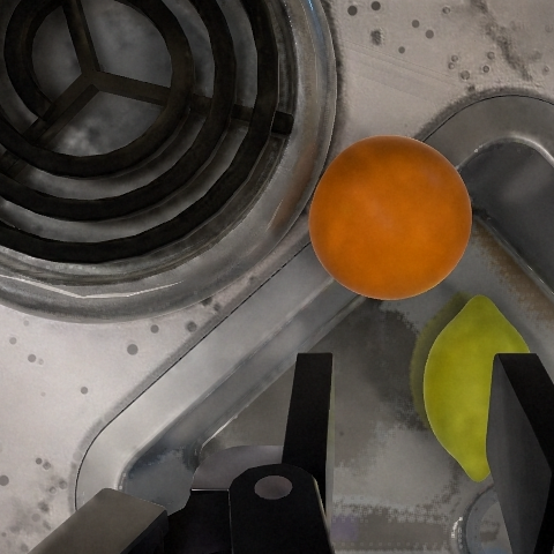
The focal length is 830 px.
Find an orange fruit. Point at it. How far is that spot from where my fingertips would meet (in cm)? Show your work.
Where the fingertips would meet: pixel (409, 405), depth: about 14.9 cm
Orange fruit: pixel (388, 229), depth: about 19.6 cm
Forward = object depth - fingertip depth = 19.6 - 14.9 = 4.7 cm
Right of the fingertips: about -0.1 cm
Down from the fingertips: about -3.5 cm
Total distance = sqrt(forward^2 + right^2 + down^2) = sqrt(4.7^2 + (-0.1)^2 + (-3.5)^2) = 5.9 cm
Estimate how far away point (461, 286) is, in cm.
30.5
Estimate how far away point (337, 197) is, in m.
0.20
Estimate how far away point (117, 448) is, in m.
0.23
